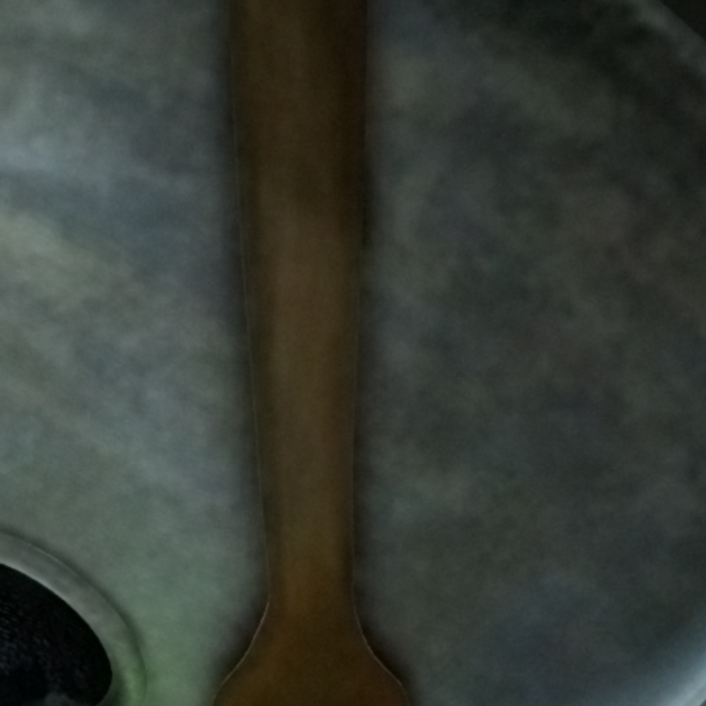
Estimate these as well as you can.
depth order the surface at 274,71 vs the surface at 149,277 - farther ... The surface at 149,277
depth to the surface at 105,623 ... 16.1 centimeters
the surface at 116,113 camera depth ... 12.0 centimeters
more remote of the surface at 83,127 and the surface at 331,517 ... The surface at 331,517
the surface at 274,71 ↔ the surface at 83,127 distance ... 4.6 centimeters
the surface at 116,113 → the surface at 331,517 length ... 10.9 centimeters
